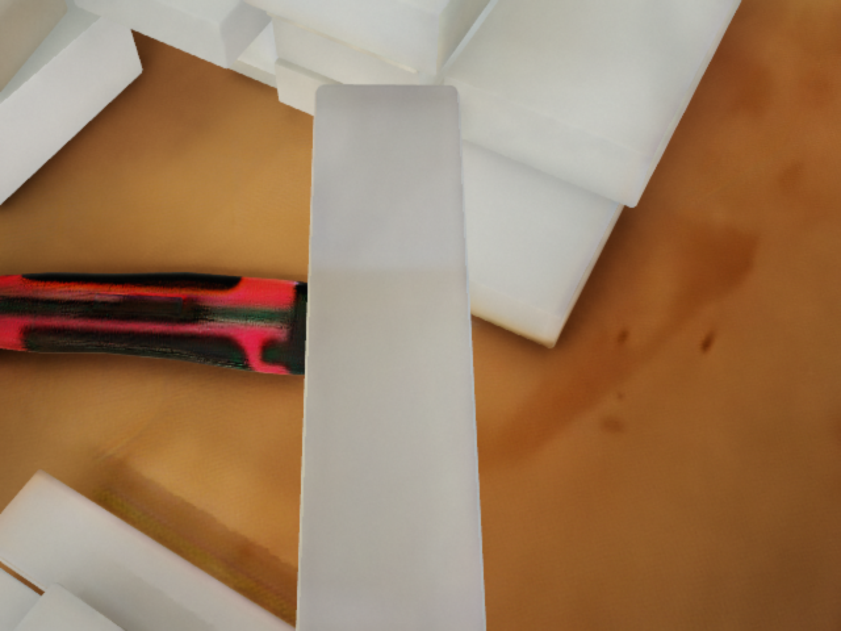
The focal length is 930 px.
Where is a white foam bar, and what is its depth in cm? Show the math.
Location: (388, 182)
Endpoints: (304, 357), (472, 357)
Apparent span = 472 − 304 = 168 px
Real span ≈ 2.9 cm
Depth = focal length × real span ÷ apparent span = 930 × 2.9 ÷ 168 = 16.1 cm
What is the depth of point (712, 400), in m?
0.378
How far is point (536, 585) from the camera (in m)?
0.336
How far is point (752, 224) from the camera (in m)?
0.426
